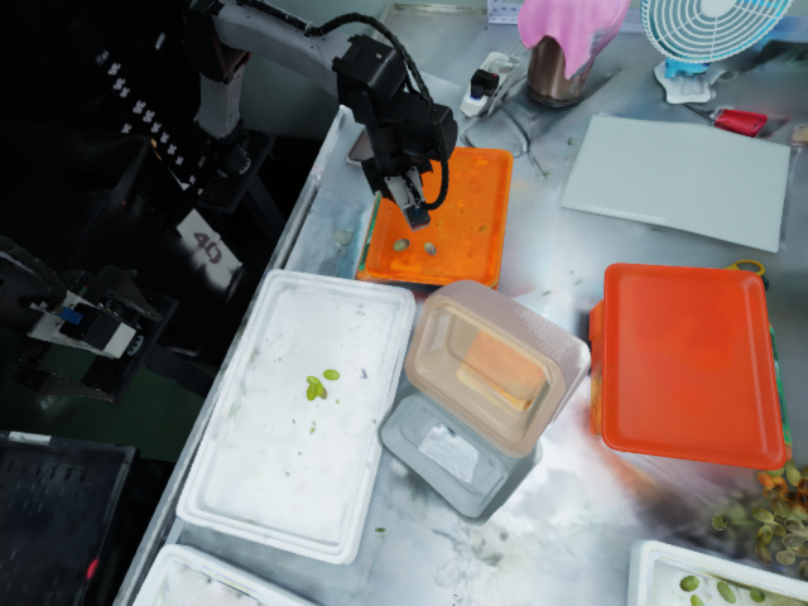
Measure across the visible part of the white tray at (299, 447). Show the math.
True size ≈ 46.9 cm
Opposite edges: (262, 544), (335, 277)
Size in pixels = √((335 - 262)² + (544 - 277)²) = 277 px
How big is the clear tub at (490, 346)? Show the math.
True size ≈ 20.3 cm
Opposite edges: (414, 331), (547, 421)
Size in pixels = √((547 - 414)² + (421 - 331)²) = 161 px
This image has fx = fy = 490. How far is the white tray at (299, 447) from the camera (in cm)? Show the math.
Depth = focal length × true size / size in pixels = 490 × 46.9 / 277 = 83.0 cm
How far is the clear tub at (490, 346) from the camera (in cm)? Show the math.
Depth = focal length × true size / size in pixels = 490 × 20.3 / 161 = 61.8 cm
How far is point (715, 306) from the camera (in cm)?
74.8
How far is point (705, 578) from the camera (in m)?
0.685
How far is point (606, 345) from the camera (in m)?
0.735
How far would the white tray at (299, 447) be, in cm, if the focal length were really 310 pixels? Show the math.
Depth = focal length × true size / size in pixels = 310 × 46.9 / 277 = 52.5 cm
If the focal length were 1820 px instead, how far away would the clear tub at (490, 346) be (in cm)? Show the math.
Depth = focal length × true size / size in pixels = 1820 × 20.3 / 161 = 229.5 cm
